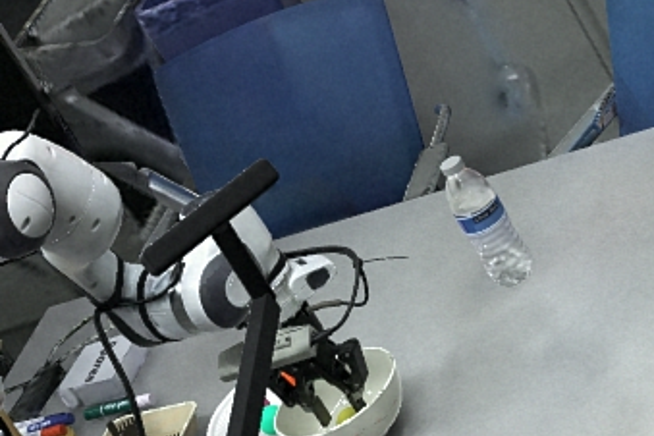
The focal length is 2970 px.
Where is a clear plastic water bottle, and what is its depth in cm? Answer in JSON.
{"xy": [483, 215], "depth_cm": 386.4}
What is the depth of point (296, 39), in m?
4.714
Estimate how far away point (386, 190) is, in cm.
469.3
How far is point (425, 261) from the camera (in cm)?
410.7
